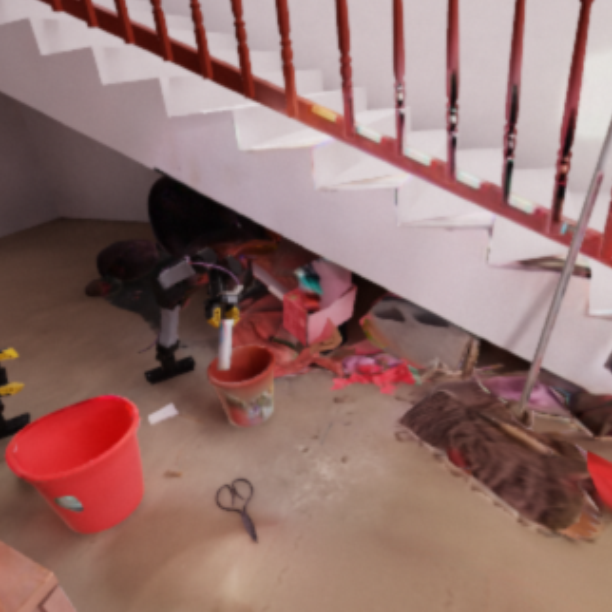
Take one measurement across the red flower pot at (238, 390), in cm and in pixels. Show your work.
Real size ≈ 28.2 cm
Edges: (241, 345), (241, 427)
Apparent size = 427 − 345 = 82 px
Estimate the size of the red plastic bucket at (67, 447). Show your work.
Real size ≈ 35.3 cm
Edges: (49, 414), (138, 503)
Apparent size = √((138 − 49)² + (503 − 414)²) = 126 px
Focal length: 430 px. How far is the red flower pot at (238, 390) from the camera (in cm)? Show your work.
Depth = focal length × real size / apparent size = 430 × 28.2 / 82 = 147.9 cm
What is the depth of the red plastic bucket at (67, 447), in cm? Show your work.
Depth = focal length × real size / apparent size = 430 × 35.3 / 126 = 120.5 cm
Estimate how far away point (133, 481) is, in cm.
118.1
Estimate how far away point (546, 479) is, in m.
1.149
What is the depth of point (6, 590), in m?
0.573
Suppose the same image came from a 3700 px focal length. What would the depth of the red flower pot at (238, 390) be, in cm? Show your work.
Depth = focal length × real size / apparent size = 3700 × 28.2 / 82 = 1272.4 cm
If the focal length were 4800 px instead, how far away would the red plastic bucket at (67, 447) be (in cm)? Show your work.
Depth = focal length × real size / apparent size = 4800 × 35.3 / 126 = 1344.8 cm
